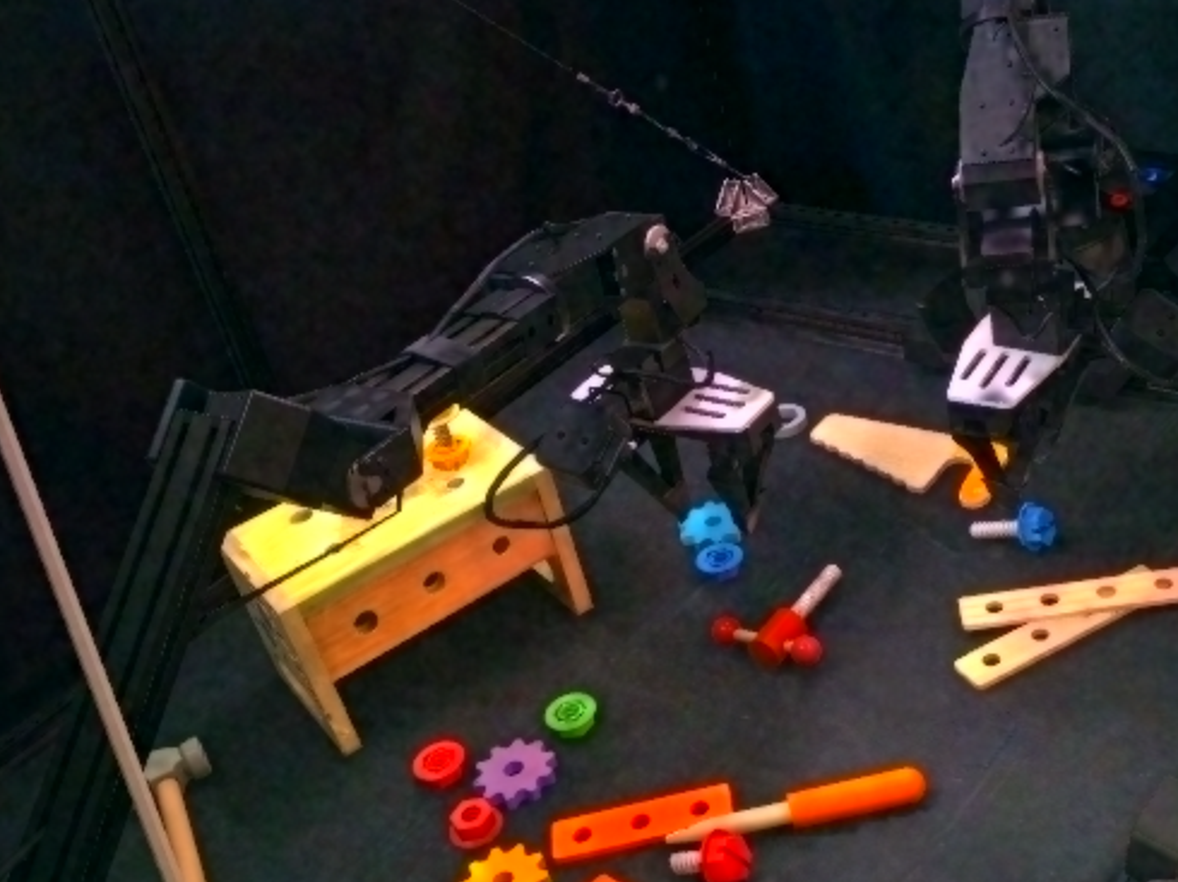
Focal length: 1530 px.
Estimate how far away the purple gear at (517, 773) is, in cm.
95.9
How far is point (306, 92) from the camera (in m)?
1.211
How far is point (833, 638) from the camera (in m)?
1.030
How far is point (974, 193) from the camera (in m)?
0.912
